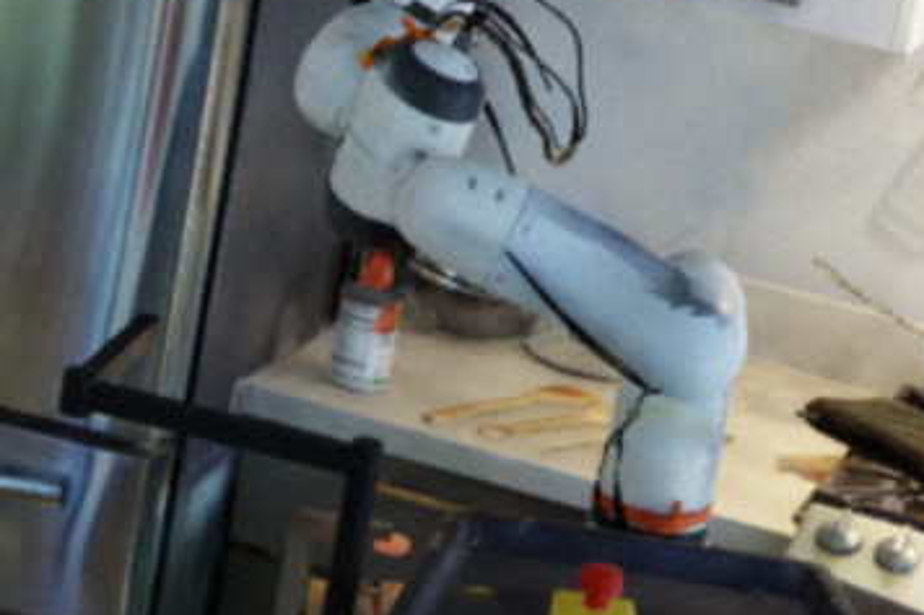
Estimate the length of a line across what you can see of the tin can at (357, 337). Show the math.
Physical span: about 7.0 cm
Opposite edges: (335, 333), (393, 344)
Span in the image = sqrt((393 - 335)^2 + (344 - 333)^2) = 59 px
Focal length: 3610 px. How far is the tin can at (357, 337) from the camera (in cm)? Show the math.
Distance from the camera = focal length * physical span / span in the image = 3610 * 7.0 / 59 = 428.3 cm
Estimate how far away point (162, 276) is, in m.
3.967
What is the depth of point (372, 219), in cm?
346.1
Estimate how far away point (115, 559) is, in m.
4.057
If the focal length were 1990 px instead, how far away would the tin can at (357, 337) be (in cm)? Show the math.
Distance from the camera = focal length * physical span / span in the image = 1990 * 7.0 / 59 = 236.1 cm
